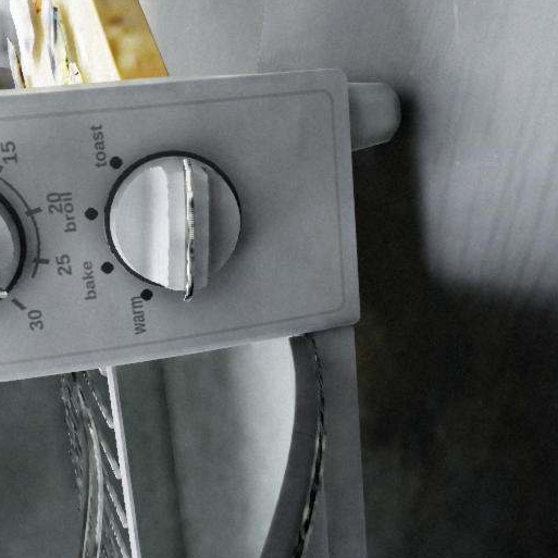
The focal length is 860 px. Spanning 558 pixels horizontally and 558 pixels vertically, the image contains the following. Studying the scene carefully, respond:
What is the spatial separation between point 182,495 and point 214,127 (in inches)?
11.97

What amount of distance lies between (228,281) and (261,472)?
0.359 feet

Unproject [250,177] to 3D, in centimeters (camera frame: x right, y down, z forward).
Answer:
(-0.8, -2.8, 24.0)

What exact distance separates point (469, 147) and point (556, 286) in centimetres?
4.9

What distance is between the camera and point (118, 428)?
27.2 centimetres

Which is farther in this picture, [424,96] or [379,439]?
[379,439]

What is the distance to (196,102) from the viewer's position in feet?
0.758

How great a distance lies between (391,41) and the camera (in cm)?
27.0

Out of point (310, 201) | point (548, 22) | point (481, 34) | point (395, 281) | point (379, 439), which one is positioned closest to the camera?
point (548, 22)

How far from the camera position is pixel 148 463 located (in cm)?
48.8

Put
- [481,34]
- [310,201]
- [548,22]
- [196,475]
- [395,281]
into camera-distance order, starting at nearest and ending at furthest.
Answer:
[548,22] < [481,34] < [310,201] < [395,281] < [196,475]

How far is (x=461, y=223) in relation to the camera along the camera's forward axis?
0.248m

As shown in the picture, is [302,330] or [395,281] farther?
[395,281]

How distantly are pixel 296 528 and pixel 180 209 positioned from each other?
9.1cm

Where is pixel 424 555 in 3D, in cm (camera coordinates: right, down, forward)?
(5.2, 9.8, 30.5)

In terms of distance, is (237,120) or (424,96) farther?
(424,96)

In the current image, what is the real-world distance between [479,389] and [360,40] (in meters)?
0.122

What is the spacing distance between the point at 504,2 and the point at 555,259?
0.212 ft

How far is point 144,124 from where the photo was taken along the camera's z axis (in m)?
0.228

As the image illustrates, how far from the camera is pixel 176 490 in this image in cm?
49.8

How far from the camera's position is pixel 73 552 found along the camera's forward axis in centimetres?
48.3

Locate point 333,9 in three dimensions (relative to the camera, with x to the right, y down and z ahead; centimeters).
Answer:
(1.9, -9.5, 30.5)

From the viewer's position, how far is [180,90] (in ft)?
0.752
